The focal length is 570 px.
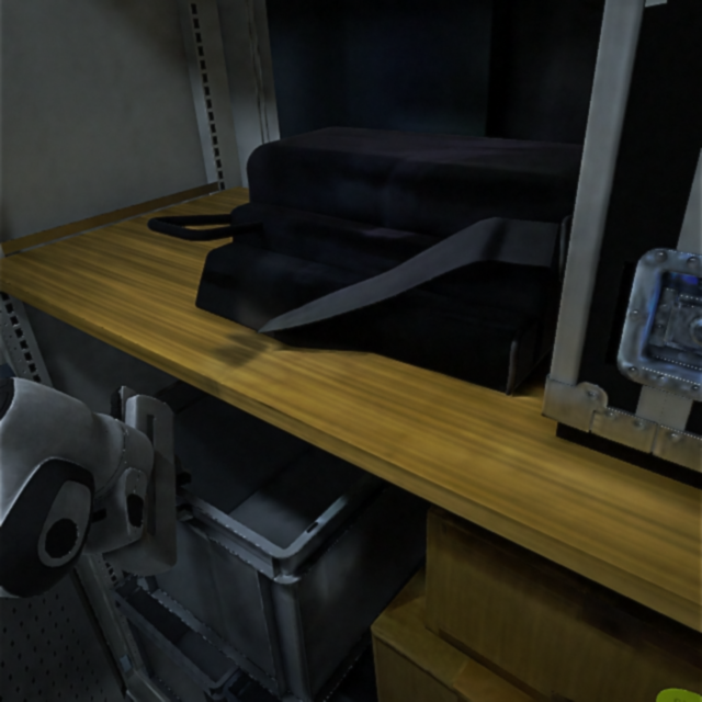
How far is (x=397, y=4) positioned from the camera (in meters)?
0.77

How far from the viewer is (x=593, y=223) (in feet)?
1.28

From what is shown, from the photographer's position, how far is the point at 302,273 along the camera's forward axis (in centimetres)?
66.7

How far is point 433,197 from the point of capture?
0.61 metres

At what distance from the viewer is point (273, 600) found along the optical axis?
702 mm

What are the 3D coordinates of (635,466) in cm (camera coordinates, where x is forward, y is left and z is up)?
(45.9, -22.8, -9.3)

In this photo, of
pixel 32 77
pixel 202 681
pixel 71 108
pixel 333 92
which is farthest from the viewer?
pixel 202 681

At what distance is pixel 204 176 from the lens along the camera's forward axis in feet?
4.31

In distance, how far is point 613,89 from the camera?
349mm

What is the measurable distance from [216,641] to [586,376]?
27.87 inches

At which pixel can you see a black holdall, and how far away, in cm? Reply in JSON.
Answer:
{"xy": [487, 227], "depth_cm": 51.4}

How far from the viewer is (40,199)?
104.8cm

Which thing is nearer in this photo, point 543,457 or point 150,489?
point 543,457

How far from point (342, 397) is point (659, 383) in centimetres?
28.0

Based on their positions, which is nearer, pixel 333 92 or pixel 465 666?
pixel 465 666

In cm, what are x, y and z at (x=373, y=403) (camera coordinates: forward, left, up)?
(55.7, -2.2, -5.1)

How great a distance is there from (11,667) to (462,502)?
38.88 inches

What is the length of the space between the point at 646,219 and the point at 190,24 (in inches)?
43.11
